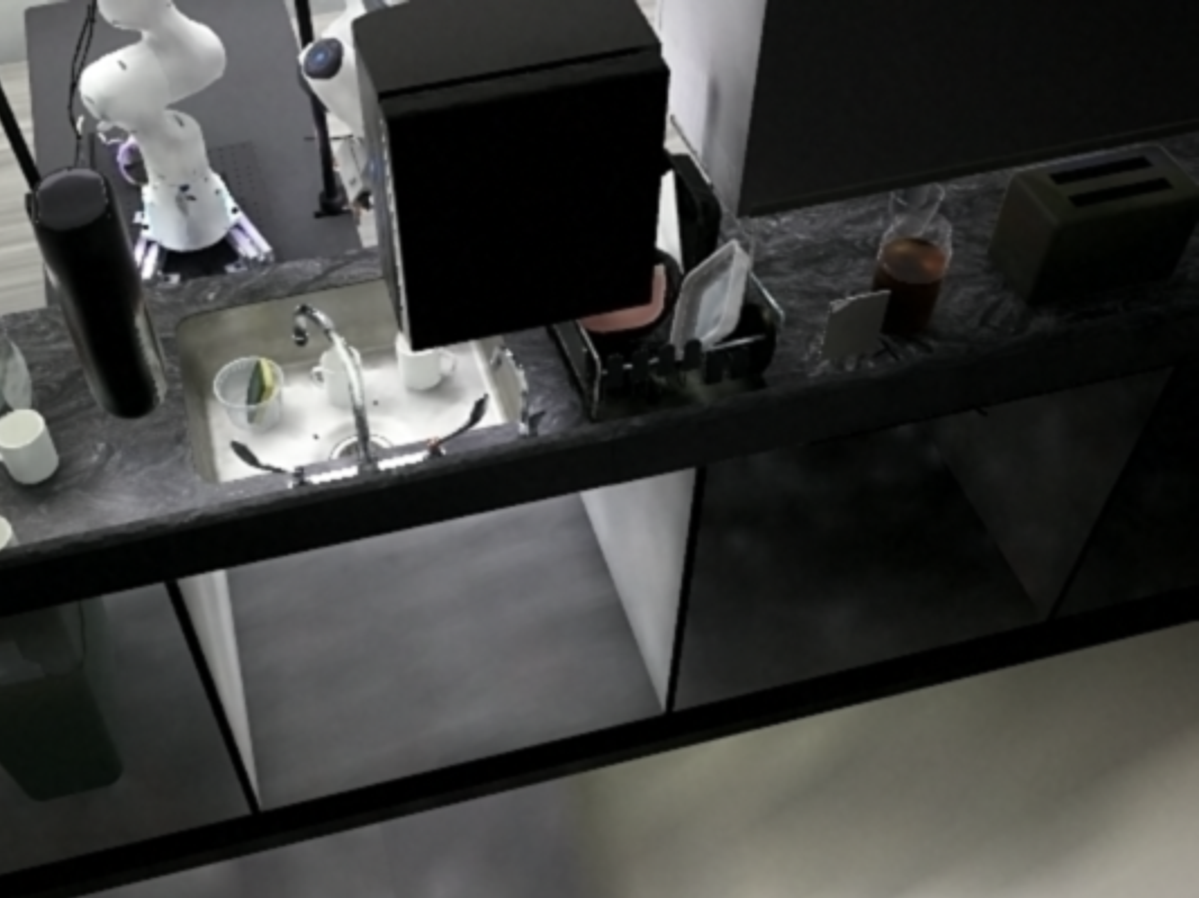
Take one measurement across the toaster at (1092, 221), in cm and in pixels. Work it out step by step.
True span ≈ 22.6 cm
Edge pixels: (1080, 157), (1107, 292)
Span in pixels = √((1107 - 1080)² + (292 - 157)²) = 138 px
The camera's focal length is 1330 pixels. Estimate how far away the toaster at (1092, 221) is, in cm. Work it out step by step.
Distance from the camera = focal length · true span / span in pixels = 1330 · 22.6 / 138 = 217.8 cm
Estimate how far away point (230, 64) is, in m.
2.974
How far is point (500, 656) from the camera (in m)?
2.678
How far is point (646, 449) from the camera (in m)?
1.942
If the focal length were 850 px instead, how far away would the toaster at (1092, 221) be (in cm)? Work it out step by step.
Distance from the camera = focal length · true span / span in pixels = 850 · 22.6 / 138 = 139.2 cm
